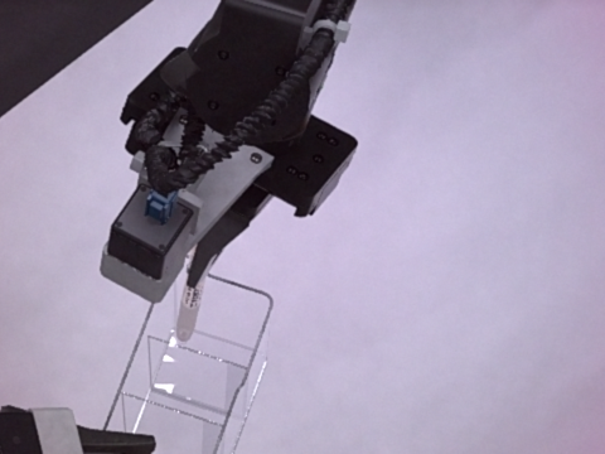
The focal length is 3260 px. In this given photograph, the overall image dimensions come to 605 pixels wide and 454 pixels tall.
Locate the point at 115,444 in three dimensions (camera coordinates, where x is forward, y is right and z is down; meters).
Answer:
(1.560, -0.090, 0.104)

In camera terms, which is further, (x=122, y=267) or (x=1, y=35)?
(x=1, y=35)

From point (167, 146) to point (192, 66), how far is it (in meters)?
0.06

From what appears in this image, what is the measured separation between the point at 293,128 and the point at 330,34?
48 mm

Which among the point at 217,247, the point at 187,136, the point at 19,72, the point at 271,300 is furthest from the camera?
the point at 19,72

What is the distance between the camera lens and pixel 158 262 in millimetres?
1475

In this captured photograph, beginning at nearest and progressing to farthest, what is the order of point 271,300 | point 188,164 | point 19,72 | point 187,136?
1. point 188,164
2. point 187,136
3. point 271,300
4. point 19,72

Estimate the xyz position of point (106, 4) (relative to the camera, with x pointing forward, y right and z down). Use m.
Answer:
(2.177, -0.131, -0.149)

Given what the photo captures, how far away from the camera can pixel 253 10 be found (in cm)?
141.1

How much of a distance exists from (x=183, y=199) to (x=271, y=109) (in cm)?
11.9

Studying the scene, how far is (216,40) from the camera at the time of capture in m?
1.42

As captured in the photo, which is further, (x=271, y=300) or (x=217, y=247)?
(x=271, y=300)

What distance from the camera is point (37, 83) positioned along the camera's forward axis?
2151mm

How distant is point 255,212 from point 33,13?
662 mm

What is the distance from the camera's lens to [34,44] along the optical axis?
2162 mm

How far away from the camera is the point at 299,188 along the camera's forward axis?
152.8 cm

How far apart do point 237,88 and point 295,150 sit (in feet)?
0.41

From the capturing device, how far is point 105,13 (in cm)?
217.4

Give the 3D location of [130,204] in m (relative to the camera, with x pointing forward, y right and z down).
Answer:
(1.478, -0.078, -0.010)

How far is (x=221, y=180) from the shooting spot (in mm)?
1516

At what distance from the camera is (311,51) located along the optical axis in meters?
1.40

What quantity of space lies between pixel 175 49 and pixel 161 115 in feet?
0.26

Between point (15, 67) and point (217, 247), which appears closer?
point (217, 247)
